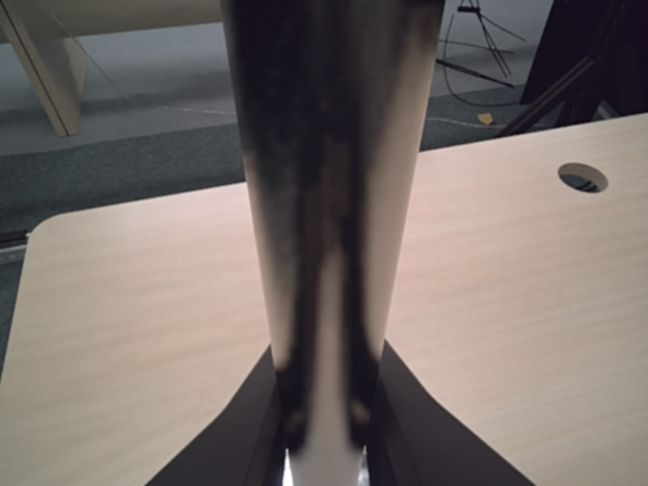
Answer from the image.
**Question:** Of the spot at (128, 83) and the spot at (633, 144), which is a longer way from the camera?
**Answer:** the spot at (128, 83)

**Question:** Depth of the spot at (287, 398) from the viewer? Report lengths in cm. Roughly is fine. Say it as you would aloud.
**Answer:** eight centimetres

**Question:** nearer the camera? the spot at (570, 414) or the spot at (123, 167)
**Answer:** the spot at (570, 414)

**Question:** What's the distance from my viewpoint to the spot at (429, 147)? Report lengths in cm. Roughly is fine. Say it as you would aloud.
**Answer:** one hundred fifty-six centimetres

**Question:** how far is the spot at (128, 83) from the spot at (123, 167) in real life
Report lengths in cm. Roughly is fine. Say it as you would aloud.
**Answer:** fifty-five centimetres

